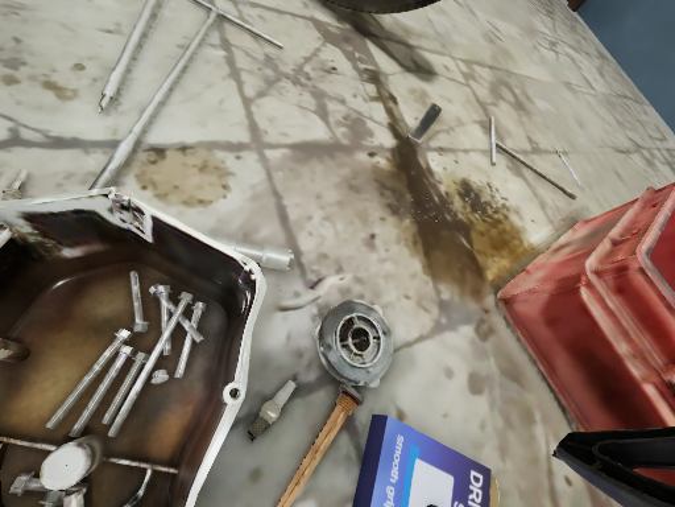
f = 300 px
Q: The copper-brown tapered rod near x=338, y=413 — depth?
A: 0.276 m
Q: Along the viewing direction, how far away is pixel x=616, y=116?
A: 1.199 m
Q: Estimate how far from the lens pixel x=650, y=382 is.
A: 0.339 m
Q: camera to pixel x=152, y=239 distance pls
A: 0.225 m
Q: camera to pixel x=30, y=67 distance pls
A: 0.294 m
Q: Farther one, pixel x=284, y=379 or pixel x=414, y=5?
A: pixel x=414, y=5
